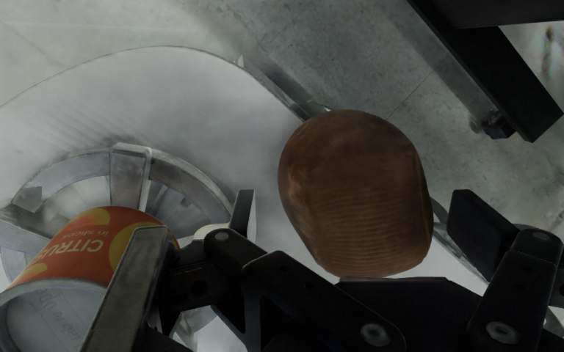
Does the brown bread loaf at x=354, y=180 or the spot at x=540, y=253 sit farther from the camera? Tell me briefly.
Probably the brown bread loaf at x=354, y=180.

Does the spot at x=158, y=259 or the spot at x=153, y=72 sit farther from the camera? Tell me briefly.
Probably the spot at x=153, y=72.

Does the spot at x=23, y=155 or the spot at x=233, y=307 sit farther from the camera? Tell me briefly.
Probably the spot at x=23, y=155.

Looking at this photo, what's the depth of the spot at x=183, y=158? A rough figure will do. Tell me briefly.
It's about 20 cm away.

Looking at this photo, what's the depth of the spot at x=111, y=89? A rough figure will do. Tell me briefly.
About 18 cm.

